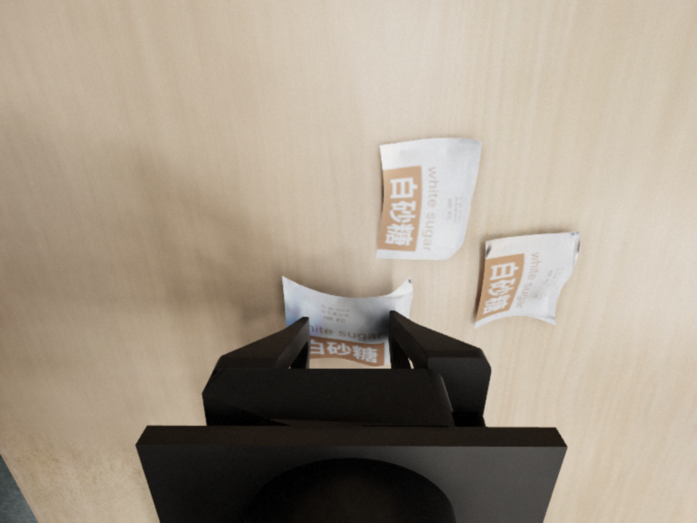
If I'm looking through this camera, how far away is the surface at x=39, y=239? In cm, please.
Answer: Estimated at 18.8 cm.
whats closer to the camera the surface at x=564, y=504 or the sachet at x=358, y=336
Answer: I'd say the sachet at x=358, y=336.
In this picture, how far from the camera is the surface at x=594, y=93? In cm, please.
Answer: The surface at x=594, y=93 sits about 18.4 cm away.
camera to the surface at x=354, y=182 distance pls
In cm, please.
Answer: 19.0 cm, roughly.
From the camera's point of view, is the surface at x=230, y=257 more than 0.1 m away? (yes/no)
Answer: Yes.
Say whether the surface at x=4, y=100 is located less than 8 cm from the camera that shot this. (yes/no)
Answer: No.
